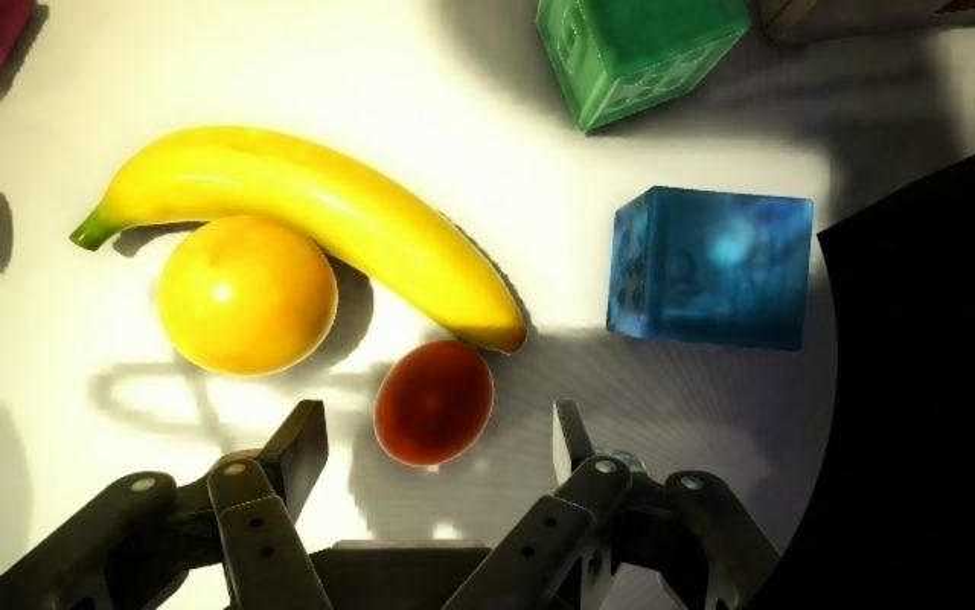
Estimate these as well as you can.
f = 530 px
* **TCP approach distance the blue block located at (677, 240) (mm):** 17
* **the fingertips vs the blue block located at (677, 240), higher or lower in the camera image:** lower
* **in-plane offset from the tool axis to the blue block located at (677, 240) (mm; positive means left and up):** [-80, +57]
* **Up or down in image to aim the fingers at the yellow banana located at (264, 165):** up
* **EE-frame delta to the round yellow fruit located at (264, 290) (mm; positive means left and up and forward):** [+58, +41, +7]
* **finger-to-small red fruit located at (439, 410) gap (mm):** 9
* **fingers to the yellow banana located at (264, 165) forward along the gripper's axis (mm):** 36
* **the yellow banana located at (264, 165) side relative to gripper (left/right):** left
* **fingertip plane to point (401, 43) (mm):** 93
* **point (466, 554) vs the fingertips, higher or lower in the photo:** lower
